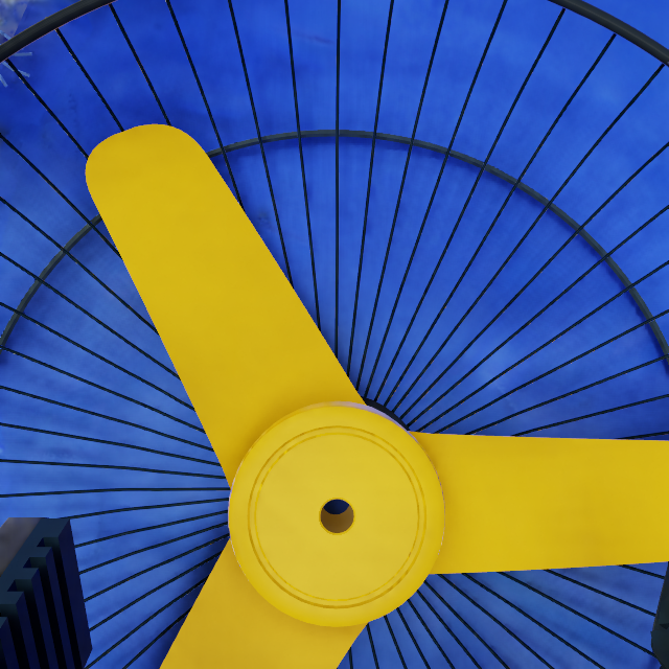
In the depth comparison of point (186,473) and point (224,664), the closer one is point (224,664).
Point (379,549) sits six inches from the camera.
Relative to the camera, point (667,395) is deeper than point (12,557) by four inches.
Point (366,136) sits eight inches from the camera.
Measured from the camera, point (110,152) is seven inches away.
Point (110,152) and point (366,136) are three inches apart.
